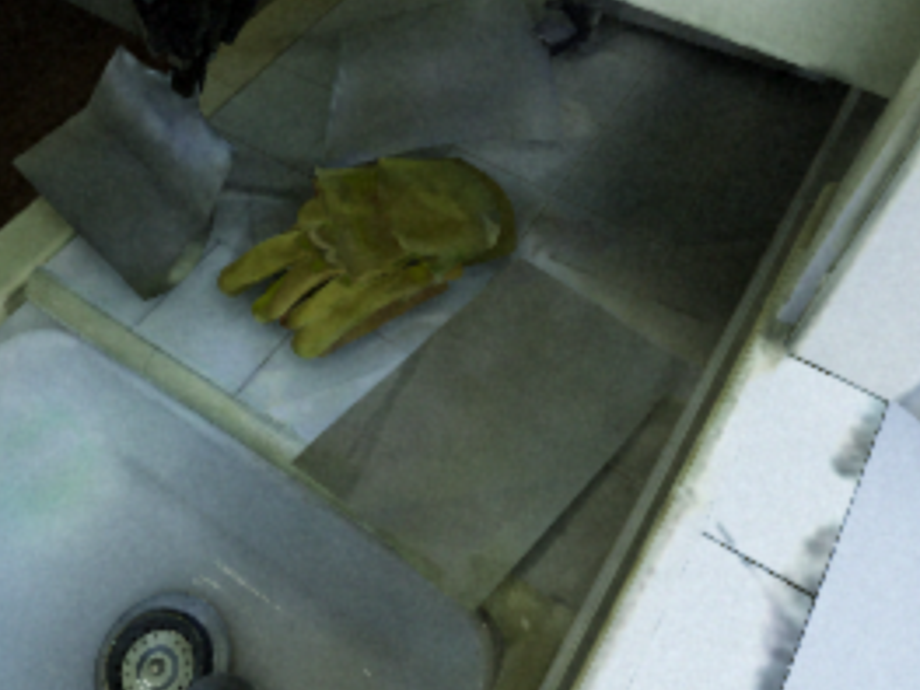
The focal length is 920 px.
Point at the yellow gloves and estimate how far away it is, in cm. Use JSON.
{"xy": [432, 211], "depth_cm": 75.8}
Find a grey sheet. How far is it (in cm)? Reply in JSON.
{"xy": [484, 422], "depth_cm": 68.8}
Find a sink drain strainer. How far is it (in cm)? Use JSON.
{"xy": [173, 660], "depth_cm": 77.2}
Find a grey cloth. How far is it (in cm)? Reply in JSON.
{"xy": [127, 211], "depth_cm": 80.2}
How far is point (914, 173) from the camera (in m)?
0.319
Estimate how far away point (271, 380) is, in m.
0.718
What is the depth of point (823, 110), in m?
0.904
